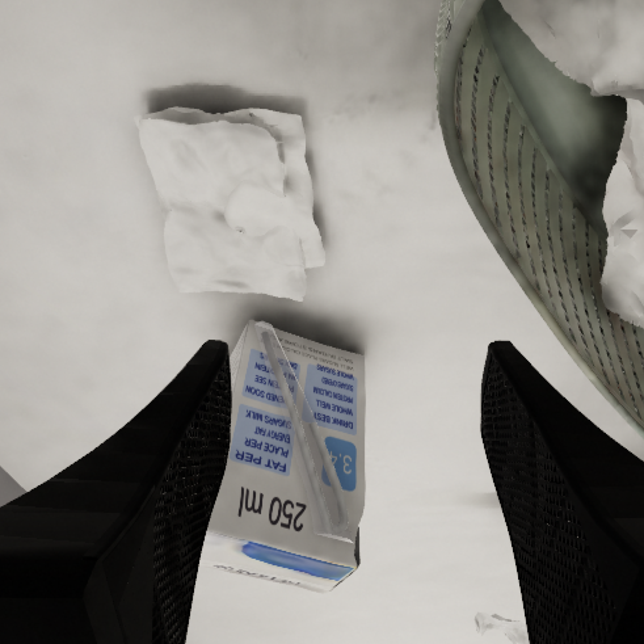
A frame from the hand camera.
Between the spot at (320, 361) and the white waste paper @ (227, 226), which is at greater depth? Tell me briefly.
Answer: The spot at (320, 361) lies farther out.
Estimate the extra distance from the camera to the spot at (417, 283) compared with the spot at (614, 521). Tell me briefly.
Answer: It's 7.6 inches deeper.
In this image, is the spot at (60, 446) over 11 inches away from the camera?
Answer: Yes
